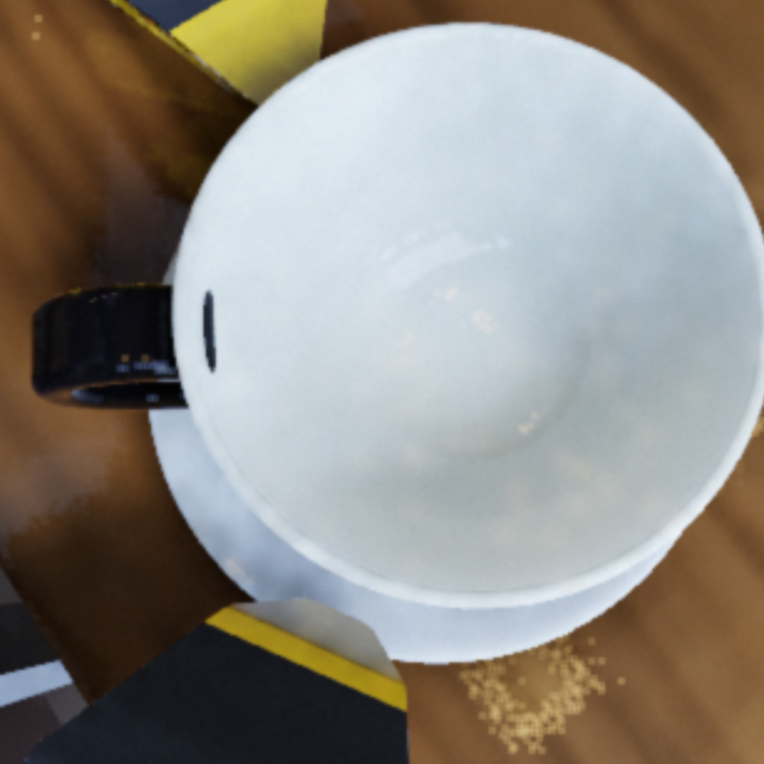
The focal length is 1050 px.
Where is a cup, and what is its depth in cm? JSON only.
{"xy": [539, 239], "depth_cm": 23.8}
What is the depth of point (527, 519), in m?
0.214
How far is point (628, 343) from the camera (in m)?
0.229
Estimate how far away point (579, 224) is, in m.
0.233
